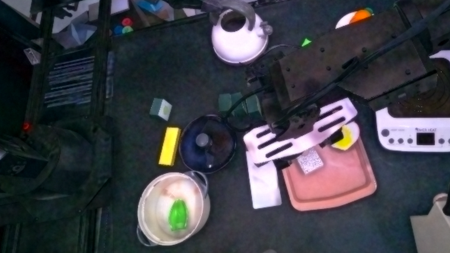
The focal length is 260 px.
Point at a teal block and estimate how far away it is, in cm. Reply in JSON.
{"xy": [250, 105], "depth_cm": 49.2}
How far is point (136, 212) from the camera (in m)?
0.504
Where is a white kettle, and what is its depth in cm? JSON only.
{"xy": [234, 24], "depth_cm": 60.2}
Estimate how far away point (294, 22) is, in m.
0.580
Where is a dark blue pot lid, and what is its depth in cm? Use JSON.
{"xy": [203, 150], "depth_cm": 50.4}
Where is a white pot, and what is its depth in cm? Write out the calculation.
Pixel: (151, 223)
Edge pixels: (138, 210), (210, 206)
Size in the image = sqrt((210 - 138)^2 + (210 - 206)^2) = 72 px
Real size: about 12.2 cm
Depth = focal length * real size / size in the image = 260 * 12.2 / 72 = 44.1 cm
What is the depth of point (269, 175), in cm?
47.7
